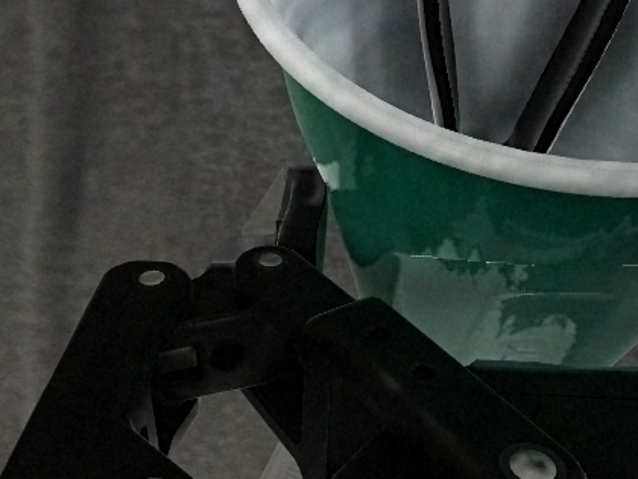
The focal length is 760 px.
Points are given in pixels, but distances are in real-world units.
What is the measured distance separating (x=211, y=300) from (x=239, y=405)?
19.1cm

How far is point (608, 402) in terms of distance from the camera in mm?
99

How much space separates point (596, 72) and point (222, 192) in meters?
0.136

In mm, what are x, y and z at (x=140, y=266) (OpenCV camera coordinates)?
(-28, 4, 121)

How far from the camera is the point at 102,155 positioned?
264 millimetres

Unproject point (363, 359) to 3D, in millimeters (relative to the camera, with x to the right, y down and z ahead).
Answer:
(6, 15, 95)

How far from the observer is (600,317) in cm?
12.6

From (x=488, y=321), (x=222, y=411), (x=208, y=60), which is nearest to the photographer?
(x=488, y=321)

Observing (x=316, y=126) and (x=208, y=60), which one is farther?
(x=208, y=60)

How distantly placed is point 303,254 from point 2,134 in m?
0.172

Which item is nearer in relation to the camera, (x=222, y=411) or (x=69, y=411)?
(x=69, y=411)

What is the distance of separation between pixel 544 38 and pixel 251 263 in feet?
0.299

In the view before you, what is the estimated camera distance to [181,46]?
244 mm

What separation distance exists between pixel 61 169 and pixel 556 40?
0.172 metres

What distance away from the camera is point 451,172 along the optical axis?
8.9 cm

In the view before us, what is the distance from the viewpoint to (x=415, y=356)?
96mm

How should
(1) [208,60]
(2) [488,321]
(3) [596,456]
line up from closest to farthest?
(3) [596,456] → (2) [488,321] → (1) [208,60]

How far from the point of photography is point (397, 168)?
95 millimetres

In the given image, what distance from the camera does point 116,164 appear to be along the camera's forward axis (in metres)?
0.265

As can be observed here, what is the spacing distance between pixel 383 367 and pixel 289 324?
0.021m

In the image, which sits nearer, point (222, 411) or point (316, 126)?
point (316, 126)

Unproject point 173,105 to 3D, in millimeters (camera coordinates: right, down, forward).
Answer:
(-48, -44, 253)

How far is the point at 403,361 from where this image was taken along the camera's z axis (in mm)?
95
